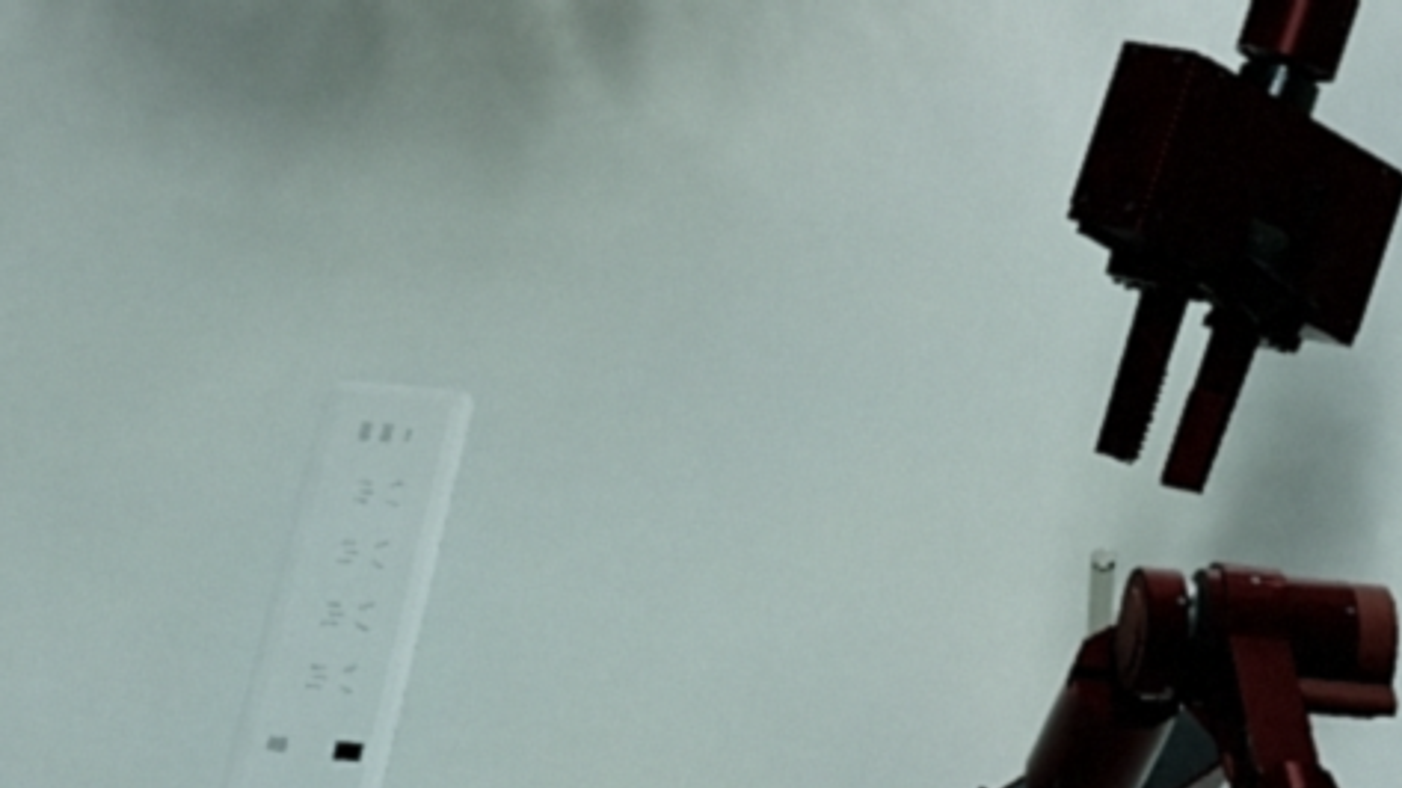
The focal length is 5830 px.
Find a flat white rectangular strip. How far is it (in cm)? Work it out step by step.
Position in the image: (345, 579)
Edges: (273, 585), (420, 622)
Span in the image = √((420 - 273)² + (622 - 585)²) = 152 px
Physical span ≈ 7.4 cm
Depth = focal length · physical span / span in the image = 5830 · 7.4 / 152 = 283.8 cm
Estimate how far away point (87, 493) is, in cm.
279.0
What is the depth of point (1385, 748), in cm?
268.3
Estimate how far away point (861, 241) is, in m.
2.93
